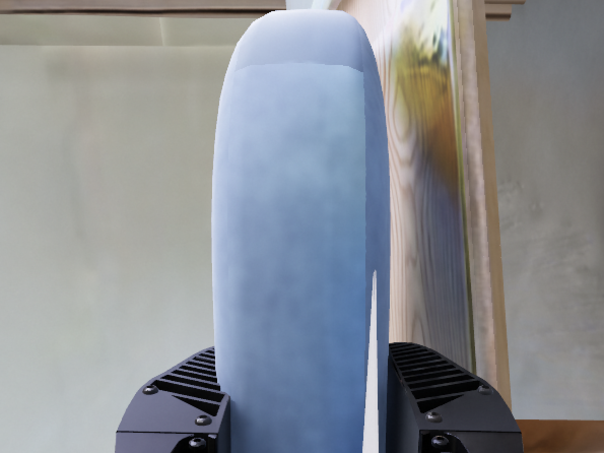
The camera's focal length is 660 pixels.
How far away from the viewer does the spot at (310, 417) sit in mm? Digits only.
157
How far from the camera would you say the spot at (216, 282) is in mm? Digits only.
162
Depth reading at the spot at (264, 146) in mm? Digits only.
152
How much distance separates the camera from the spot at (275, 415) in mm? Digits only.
157
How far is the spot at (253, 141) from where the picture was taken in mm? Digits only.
152
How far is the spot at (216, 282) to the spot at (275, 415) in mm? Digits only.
35
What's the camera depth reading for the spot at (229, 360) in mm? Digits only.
158
